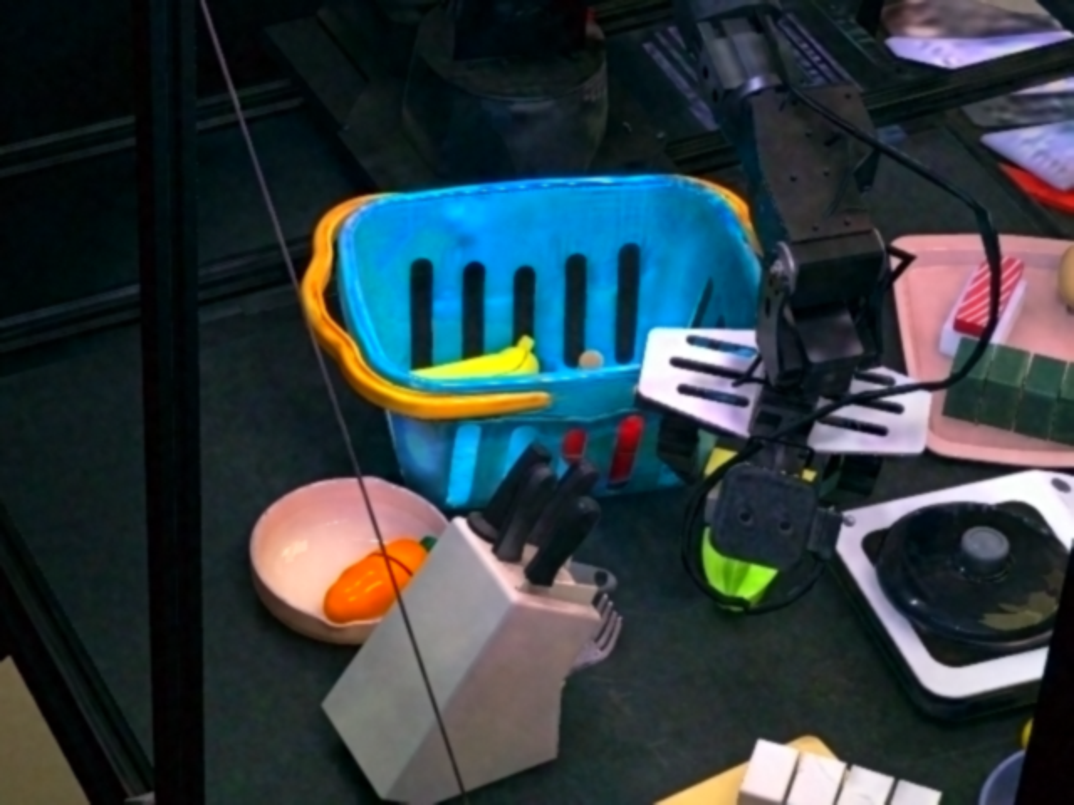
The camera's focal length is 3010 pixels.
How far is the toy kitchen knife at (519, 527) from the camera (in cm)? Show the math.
Real span ≈ 5.6 cm
Edge pixels: (506, 563), (545, 463)
Span in pixels = √((545 - 506)² + (563 - 463)²) = 107 px
Distance from the camera = focal length × real span / span in pixels = 3010 × 5.6 / 107 = 157.5 cm
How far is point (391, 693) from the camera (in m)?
1.573
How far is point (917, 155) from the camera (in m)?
2.071
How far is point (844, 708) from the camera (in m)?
1.669
